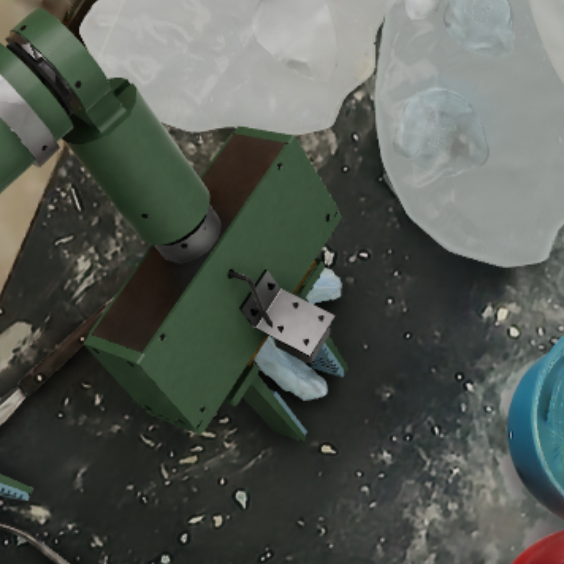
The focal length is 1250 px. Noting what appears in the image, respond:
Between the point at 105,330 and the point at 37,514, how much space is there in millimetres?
140

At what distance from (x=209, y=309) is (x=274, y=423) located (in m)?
0.13

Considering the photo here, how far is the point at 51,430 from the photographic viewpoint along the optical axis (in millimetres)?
731

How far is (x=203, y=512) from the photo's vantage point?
0.75 m

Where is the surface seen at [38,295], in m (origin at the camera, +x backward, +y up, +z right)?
(-0.743, -0.008, -0.146)

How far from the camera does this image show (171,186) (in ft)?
2.01

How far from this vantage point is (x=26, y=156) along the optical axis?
1.809 feet

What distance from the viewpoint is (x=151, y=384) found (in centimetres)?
63.8

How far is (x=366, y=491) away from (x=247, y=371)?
0.15 meters

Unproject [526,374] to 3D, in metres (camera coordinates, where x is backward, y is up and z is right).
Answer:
(-0.813, -0.059, 0.156)

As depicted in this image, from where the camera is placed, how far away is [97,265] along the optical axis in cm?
76.0

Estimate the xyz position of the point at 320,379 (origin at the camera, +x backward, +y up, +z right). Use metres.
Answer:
(-0.786, -0.060, 0.024)

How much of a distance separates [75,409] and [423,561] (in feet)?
0.79

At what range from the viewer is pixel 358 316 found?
0.82 meters

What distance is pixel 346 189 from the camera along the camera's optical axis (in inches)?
32.74

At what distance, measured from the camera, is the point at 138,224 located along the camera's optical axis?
0.62m
